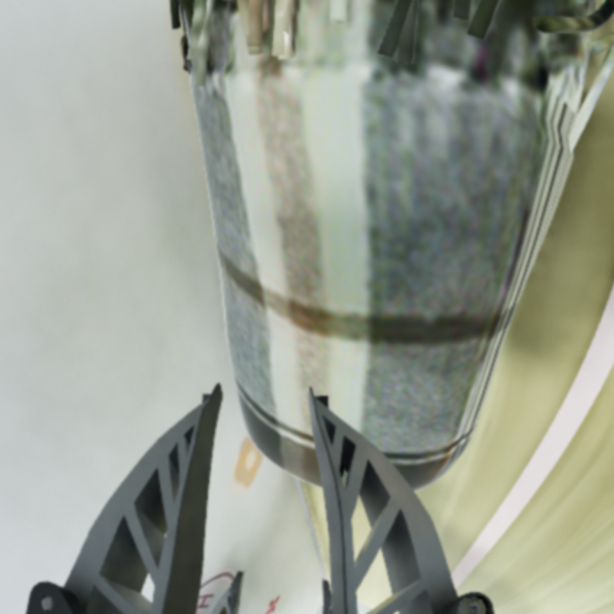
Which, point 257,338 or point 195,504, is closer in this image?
point 195,504

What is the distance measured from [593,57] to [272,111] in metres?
0.117

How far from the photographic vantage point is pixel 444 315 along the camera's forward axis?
101 mm

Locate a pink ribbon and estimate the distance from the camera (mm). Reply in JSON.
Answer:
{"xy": [606, 346], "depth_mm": 135}

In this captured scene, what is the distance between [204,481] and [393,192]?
81mm

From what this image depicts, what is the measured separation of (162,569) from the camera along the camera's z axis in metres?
0.054

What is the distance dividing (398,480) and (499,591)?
0.428m

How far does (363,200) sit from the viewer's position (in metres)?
0.085

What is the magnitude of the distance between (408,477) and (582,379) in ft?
0.330

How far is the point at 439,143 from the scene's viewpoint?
2.77 inches

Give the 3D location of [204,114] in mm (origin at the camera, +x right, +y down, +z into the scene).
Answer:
(-32, -62, 107)

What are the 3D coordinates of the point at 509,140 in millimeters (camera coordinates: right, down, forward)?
(43, -36, 68)

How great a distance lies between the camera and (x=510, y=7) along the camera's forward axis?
51mm

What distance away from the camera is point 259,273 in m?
0.124

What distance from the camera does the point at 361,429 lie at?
0.145m

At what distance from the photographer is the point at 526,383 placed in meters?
0.173

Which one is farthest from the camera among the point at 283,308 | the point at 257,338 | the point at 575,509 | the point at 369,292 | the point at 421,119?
the point at 575,509

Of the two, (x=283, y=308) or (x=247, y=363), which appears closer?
(x=283, y=308)
